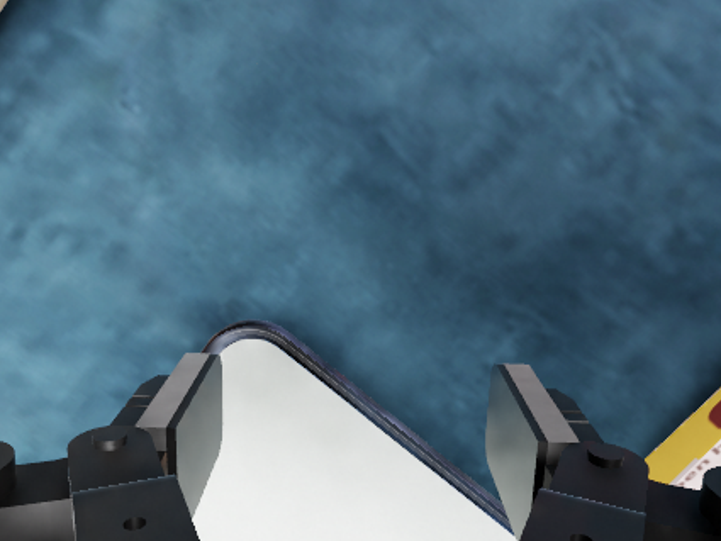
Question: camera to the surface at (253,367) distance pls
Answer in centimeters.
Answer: 19 cm

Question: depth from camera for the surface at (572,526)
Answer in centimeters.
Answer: 8 cm

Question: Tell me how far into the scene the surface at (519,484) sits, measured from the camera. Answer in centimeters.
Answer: 12 cm

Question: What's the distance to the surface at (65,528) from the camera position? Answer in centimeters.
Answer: 10 cm

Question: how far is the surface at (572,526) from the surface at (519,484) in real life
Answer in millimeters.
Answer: 44 mm

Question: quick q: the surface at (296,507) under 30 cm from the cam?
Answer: yes

